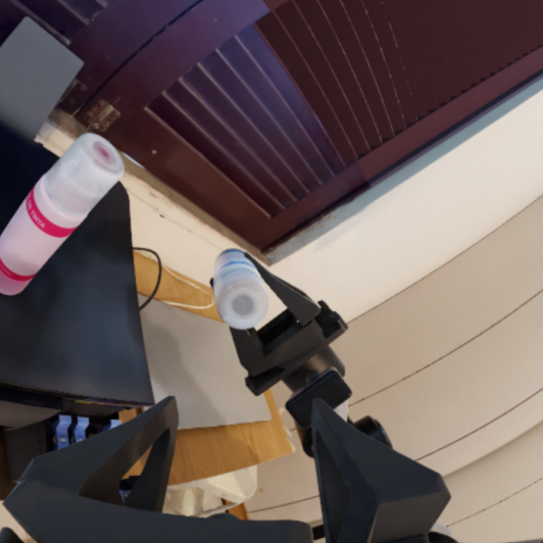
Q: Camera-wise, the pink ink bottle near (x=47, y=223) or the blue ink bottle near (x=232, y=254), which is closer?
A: the pink ink bottle
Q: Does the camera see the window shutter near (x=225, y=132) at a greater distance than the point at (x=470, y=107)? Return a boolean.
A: false
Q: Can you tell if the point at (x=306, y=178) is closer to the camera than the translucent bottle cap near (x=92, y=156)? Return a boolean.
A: false
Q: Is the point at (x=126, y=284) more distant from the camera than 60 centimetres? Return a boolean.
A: false
